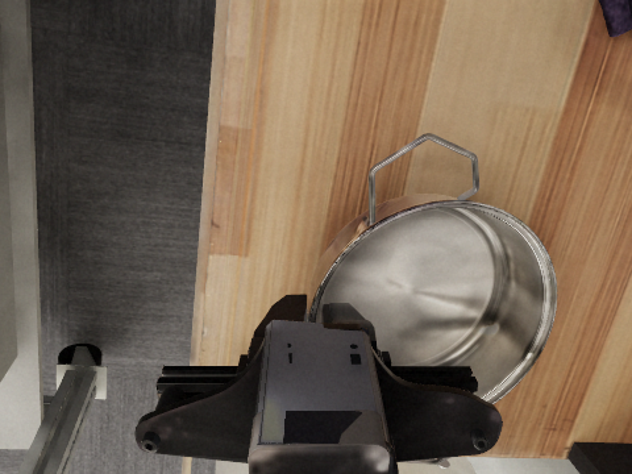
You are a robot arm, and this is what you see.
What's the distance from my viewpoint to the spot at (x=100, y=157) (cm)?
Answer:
Approx. 71.9 cm
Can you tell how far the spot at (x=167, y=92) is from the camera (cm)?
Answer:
Approx. 70.3 cm
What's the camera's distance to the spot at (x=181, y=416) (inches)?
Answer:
Approx. 5.8 in
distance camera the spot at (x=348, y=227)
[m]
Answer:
Approx. 0.214 m
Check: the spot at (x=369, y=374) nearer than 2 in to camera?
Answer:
No
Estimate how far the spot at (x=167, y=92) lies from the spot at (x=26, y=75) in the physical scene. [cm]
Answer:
Approx. 22.2 cm
